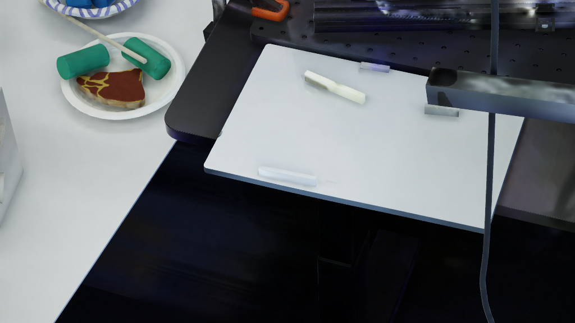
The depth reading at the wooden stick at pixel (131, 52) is 1.9 m.
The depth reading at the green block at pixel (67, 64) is 1.8 m.
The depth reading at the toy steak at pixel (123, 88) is 1.8 m.
